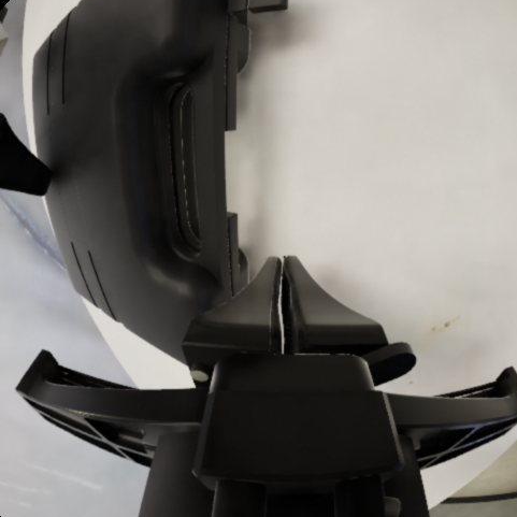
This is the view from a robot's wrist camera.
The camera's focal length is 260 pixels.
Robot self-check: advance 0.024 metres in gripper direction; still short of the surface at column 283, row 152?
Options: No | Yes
Yes
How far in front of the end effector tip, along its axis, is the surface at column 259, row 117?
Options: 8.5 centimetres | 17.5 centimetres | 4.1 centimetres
4.1 centimetres
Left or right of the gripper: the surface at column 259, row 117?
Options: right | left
left
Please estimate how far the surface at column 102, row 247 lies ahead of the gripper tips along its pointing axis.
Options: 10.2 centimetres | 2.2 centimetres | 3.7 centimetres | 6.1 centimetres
2.2 centimetres
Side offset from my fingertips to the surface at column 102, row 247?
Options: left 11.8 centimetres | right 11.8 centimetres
left 11.8 centimetres
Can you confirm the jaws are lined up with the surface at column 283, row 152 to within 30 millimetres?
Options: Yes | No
No
